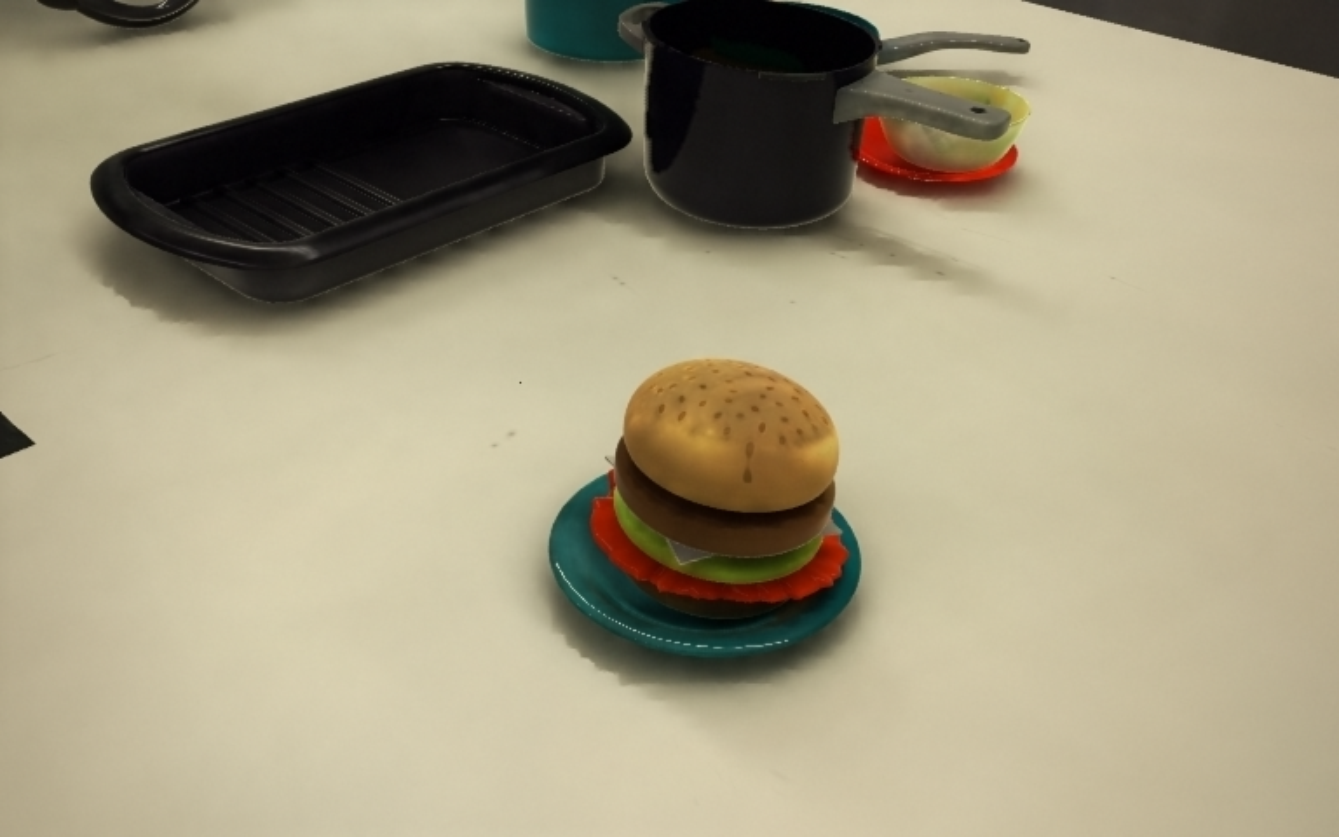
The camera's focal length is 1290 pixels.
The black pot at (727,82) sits 22.9in from the camera.
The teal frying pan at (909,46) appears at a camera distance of 32.2in.
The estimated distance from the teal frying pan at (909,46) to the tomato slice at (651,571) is 21.4in.
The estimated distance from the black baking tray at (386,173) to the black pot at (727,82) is 7.6in.
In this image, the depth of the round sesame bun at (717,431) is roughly 14.2in.
